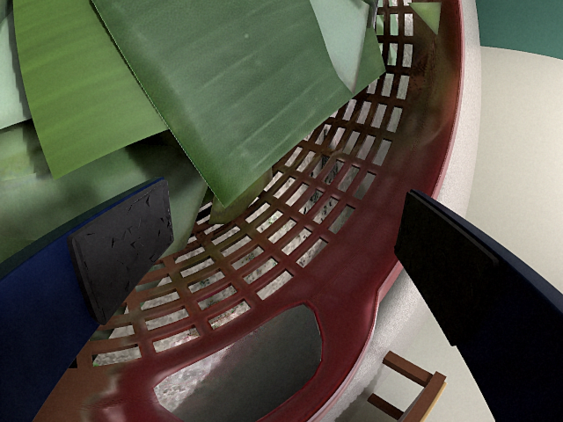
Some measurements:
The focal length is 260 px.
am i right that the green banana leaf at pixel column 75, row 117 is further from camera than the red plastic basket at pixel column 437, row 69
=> Nope
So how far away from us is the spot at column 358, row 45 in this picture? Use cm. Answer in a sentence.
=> The spot at column 358, row 45 has a depth from the camera of 15.1 centimeters.
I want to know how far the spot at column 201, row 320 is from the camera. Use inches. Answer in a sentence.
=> The distance between the lens and the spot at column 201, row 320 is 4.8 inches.
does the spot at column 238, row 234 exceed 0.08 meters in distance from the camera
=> Yep
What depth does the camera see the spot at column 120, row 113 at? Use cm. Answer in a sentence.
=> From where the picture was taken, the spot at column 120, row 113 is about 8.8 centimeters away.
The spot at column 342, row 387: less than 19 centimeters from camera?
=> Yep
